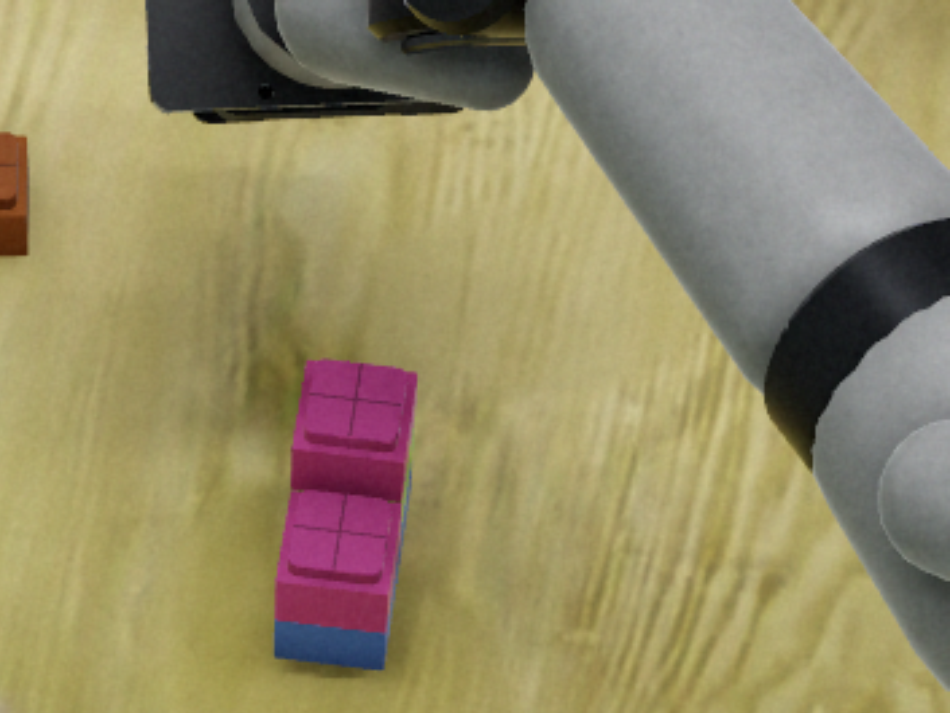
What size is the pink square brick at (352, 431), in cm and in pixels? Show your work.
Real span ≈ 3.7 cm
Endpoints: (345, 494), (361, 363)
Span in the image = √((361 − 345)² + (494 − 363)²) = 132 px
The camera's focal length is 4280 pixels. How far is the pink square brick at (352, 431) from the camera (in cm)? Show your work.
Depth = focal length × real span / span in the image = 4280 × 3.7 / 132 = 120.0 cm
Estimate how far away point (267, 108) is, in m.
1.16
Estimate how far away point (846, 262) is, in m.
0.89
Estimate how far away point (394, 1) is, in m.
1.04
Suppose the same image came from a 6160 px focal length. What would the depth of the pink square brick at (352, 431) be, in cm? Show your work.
Depth = focal length × real span / span in the image = 6160 × 3.7 / 132 = 172.7 cm
